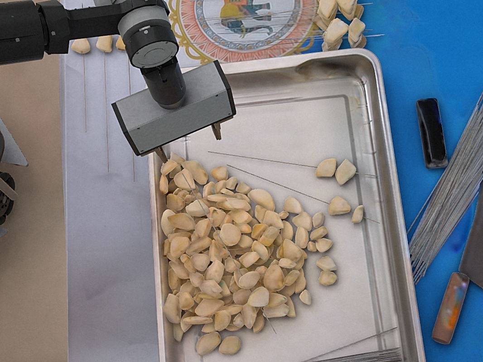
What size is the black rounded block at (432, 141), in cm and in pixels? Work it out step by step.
Actual size ≈ 11.9 cm
Endpoints: (426, 98), (437, 168)
Size in pixels = √((437 - 426)² + (168 - 98)²) = 71 px
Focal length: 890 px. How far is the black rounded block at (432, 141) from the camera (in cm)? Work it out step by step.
Depth = focal length · actual size / size in pixels = 890 · 11.9 / 71 = 149.2 cm
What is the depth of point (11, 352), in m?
2.182
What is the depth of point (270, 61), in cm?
148.5
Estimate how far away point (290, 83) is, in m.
1.522
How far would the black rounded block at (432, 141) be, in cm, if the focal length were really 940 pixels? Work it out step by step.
Depth = focal length · actual size / size in pixels = 940 · 11.9 / 71 = 157.5 cm
